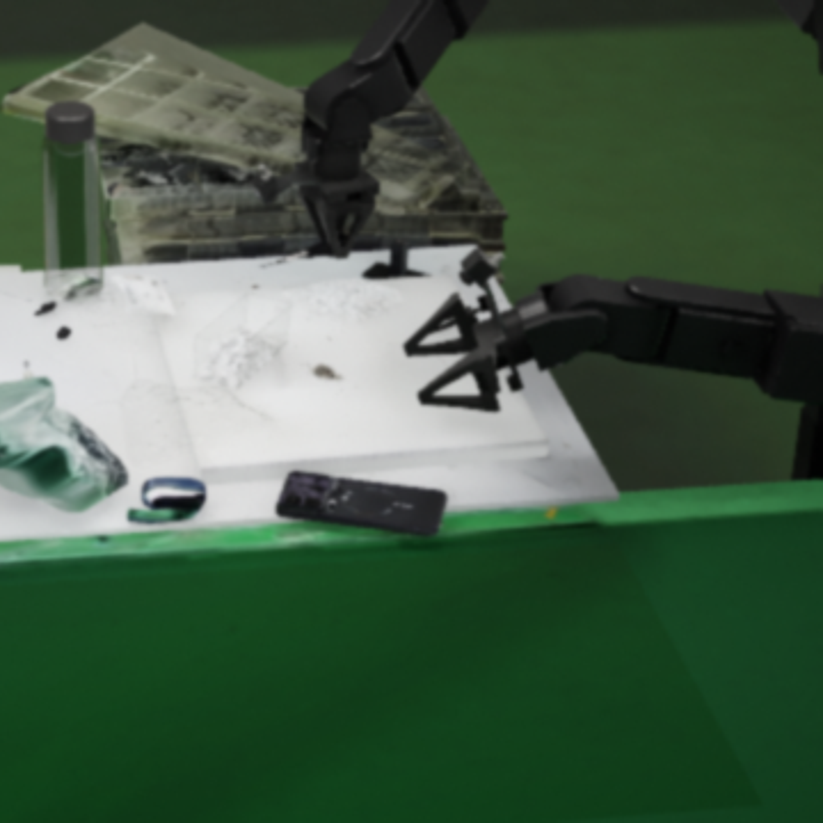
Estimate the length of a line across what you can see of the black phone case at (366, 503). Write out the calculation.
True size ≈ 16.4 cm
Edge pixels: (281, 492), (443, 514)
Apparent size = √((443 - 281)² + (514 - 492)²) = 163 px
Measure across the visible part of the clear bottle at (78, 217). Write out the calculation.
True size ≈ 7.1 cm
Edge pixels: (41, 218), (102, 217)
Apparent size = √((102 - 41)² + (218 - 217)²) = 61 px
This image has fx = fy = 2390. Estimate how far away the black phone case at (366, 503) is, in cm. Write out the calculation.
Depth = focal length × true size / apparent size = 2390 × 16.4 / 163 = 240.5 cm
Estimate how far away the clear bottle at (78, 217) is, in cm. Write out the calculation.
Depth = focal length × true size / apparent size = 2390 × 7.1 / 61 = 278.2 cm
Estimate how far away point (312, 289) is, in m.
2.799
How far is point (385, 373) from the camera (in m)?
2.624
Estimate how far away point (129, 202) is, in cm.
291.6
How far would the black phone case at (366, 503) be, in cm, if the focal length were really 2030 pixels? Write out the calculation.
Depth = focal length × true size / apparent size = 2030 × 16.4 / 163 = 204.2 cm
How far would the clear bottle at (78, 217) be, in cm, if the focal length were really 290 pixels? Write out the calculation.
Depth = focal length × true size / apparent size = 290 × 7.1 / 61 = 33.8 cm
